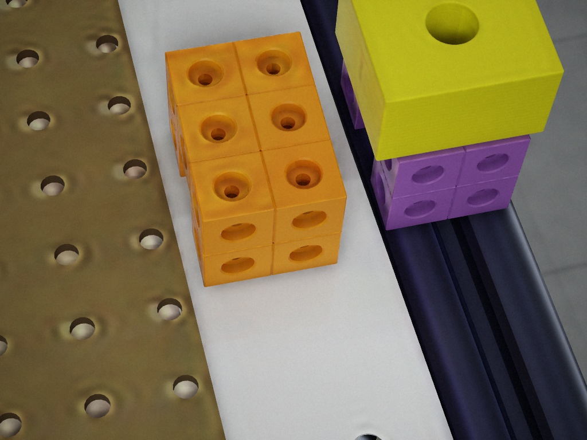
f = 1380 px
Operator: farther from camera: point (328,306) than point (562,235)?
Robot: No.
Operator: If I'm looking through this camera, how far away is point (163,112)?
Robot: 0.451 meters.
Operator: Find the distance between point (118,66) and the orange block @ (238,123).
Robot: 0.071 meters.
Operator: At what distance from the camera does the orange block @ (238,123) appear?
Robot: 0.401 meters.
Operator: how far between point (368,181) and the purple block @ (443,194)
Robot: 0.031 meters.
